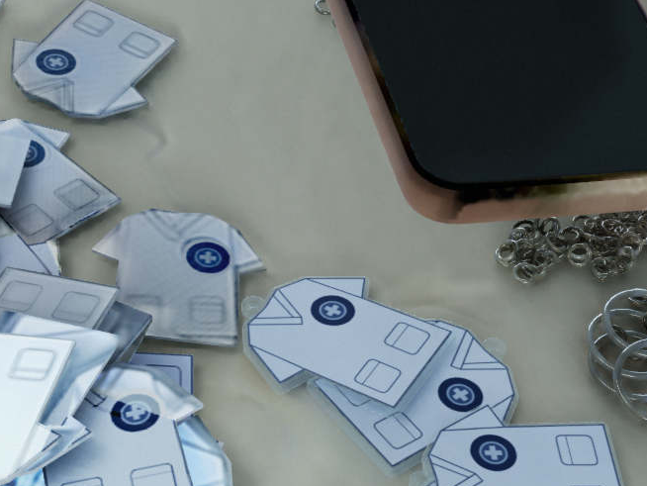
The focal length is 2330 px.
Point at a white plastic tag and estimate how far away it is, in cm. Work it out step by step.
Position in the image: (298, 337)
Endpoints: (247, 319), (440, 360)
Apparent span = sqrt((440 - 247)^2 + (360 - 319)^2) = 197 px
Actual span ≈ 5.4 cm
Depth = focal length * actual span / apparent span = 2330 * 5.4 / 197 = 63.9 cm
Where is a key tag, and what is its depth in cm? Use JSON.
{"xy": [152, 269], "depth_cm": 65.3}
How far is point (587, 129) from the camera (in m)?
0.514
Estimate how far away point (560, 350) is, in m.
0.652
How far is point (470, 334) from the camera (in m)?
0.648
